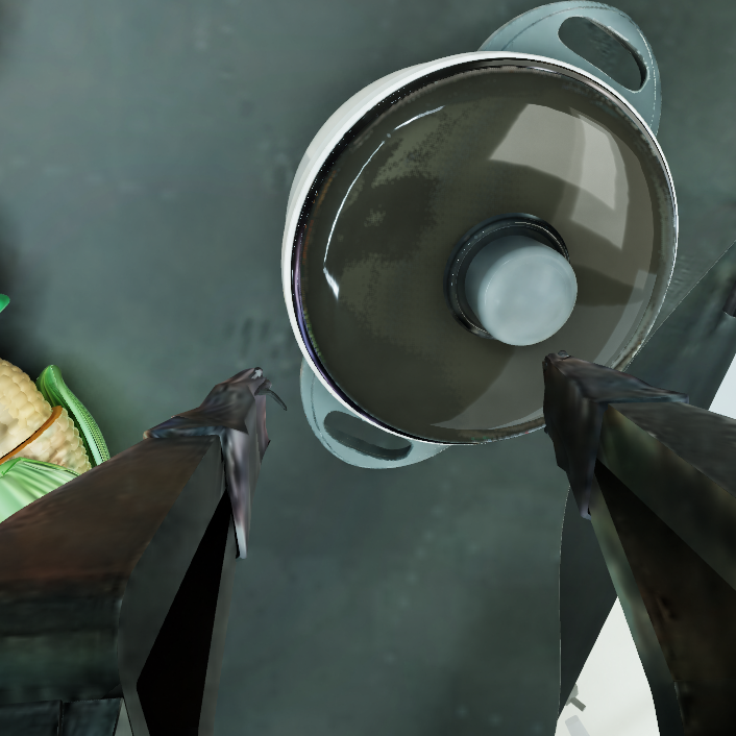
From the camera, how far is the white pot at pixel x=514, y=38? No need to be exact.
About 20 cm
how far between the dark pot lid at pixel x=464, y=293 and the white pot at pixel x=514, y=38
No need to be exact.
About 7 cm
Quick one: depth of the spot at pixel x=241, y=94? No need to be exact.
About 24 cm
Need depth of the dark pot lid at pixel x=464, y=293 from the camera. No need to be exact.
About 20 cm
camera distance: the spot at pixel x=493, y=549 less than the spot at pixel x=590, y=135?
No
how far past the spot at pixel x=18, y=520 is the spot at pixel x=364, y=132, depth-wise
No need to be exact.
About 10 cm
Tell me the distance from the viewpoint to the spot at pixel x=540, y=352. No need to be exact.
About 22 cm
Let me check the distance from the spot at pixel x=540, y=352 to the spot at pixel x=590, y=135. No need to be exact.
About 6 cm
